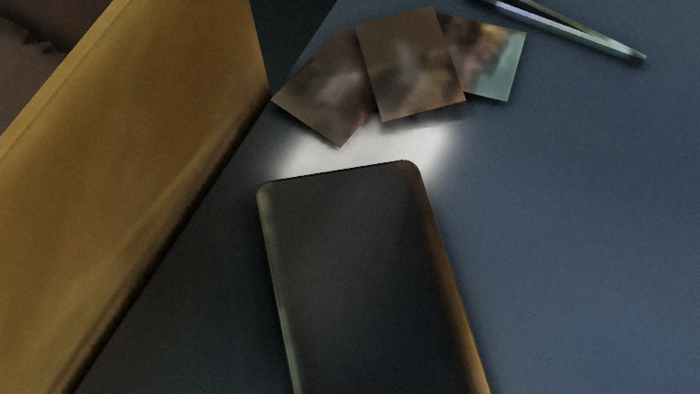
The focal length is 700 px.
**Question:** How much distance separates the camera from the brown flat rectangle near (404, 56)?
**Answer:** around 35.8 cm

**Question:** In this picture, how far from the camera is the spot at pixel (559, 279)?
**Answer:** around 31.7 cm

**Question:** How far away does the spot at pixel (203, 180) sit from the point where this was shot?
**Answer:** around 35.1 cm

